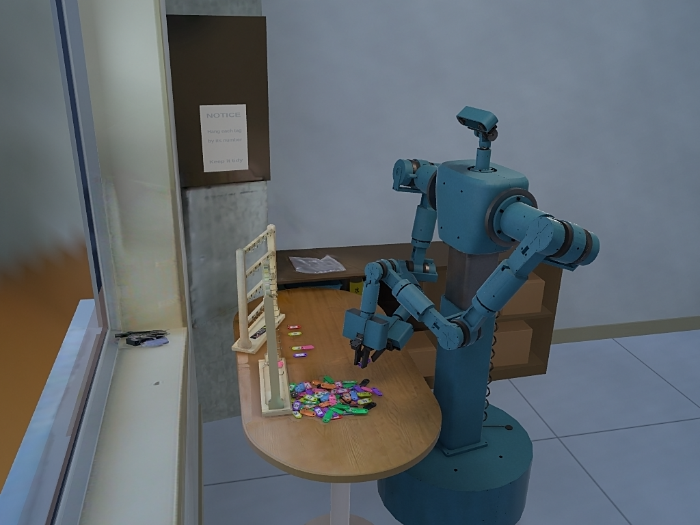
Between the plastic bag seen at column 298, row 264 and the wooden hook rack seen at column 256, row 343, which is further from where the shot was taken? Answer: the plastic bag
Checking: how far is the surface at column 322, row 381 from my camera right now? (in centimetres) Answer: 202 centimeters
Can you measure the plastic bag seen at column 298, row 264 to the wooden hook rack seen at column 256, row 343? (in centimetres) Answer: 64 centimeters
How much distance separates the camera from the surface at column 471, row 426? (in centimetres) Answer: 219 centimeters
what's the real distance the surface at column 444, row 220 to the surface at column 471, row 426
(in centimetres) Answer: 76 centimeters
